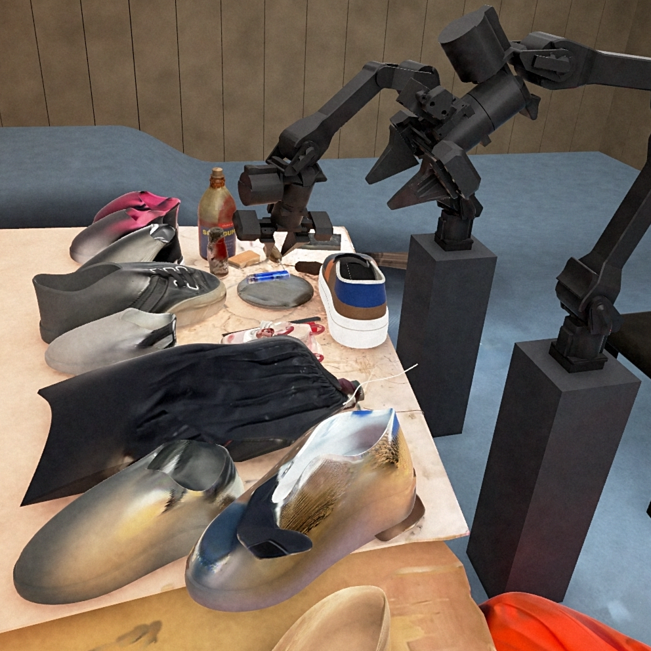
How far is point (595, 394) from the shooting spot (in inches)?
39.99

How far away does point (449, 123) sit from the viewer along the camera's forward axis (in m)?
0.78

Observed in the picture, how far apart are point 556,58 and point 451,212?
632 mm

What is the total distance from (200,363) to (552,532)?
71.4cm

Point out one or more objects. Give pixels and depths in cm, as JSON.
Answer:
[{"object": "grey round disc", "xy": [281, 292], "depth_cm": 119.1}, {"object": "shoe", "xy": [84, 548], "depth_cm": 62.8}]

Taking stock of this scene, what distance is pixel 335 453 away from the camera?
2.495ft

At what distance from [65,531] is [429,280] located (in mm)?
951

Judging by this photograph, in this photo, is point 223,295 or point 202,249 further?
point 202,249

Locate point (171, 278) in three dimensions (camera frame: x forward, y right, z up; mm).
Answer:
(1073, -247, 75)

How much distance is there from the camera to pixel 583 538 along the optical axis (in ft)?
3.94

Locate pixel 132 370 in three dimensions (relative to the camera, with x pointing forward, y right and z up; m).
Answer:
(0.834, -0.242, -0.056)

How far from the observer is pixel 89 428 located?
0.77 m

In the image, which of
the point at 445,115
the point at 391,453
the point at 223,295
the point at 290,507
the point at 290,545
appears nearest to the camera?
the point at 290,545

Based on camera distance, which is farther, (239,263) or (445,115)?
(239,263)

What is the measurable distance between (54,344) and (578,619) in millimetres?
885

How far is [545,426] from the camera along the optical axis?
104.3 centimetres

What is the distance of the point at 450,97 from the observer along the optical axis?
2.466 feet

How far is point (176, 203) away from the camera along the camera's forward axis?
1330 millimetres
